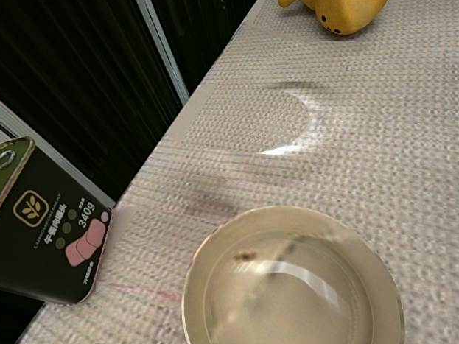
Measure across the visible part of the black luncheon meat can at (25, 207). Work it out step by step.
Actual span ~ 11.3 cm
Edge pixels: (4, 291), (40, 149)
Span in pixels = sqrt((40 - 4)**2 + (291 - 149)**2) = 146 px
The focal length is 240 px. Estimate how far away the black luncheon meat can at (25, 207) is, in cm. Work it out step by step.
Depth = focal length * actual span / span in pixels = 240 * 11.3 / 146 = 18.6 cm
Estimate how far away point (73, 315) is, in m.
0.227
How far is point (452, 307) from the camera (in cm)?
15.6
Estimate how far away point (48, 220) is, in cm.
19.8
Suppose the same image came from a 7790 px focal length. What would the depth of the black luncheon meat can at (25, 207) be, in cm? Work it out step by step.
Depth = focal length * actual span / span in pixels = 7790 * 11.3 / 146 = 602.9 cm
